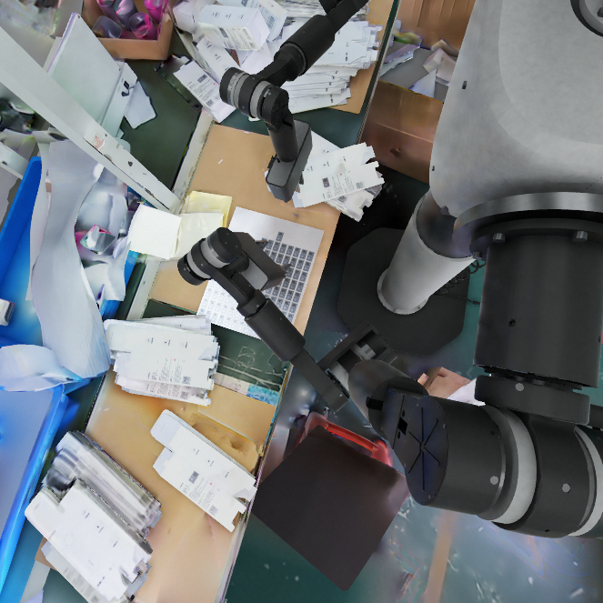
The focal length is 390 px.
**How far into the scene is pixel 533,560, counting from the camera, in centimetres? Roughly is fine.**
Depth: 144 cm.

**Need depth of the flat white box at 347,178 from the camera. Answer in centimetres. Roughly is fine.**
It's about 96 cm away.

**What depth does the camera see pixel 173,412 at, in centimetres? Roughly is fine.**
I'd estimate 94 cm.

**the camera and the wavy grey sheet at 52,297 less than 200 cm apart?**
yes

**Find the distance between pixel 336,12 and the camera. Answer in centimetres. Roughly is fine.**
Looks like 70 cm.

